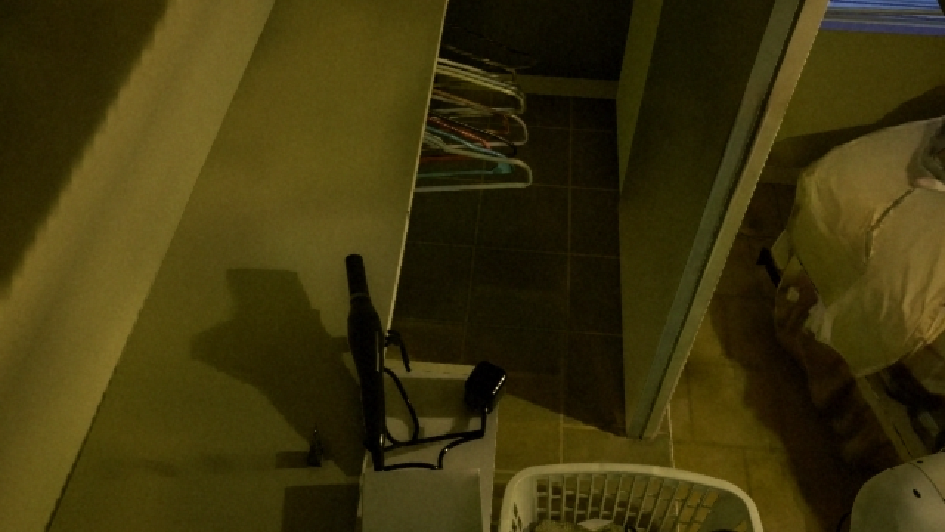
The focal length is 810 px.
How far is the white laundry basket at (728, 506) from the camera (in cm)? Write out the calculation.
True span ≈ 56.6 cm
Edge pixels: (503, 497), (749, 497)
Span in pixels = 749 - 503 = 246 px
Depth = focal length * true span / span in pixels = 810 * 56.6 / 246 = 186.4 cm
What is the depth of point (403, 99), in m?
1.16
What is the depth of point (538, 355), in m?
2.40
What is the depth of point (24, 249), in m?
0.70
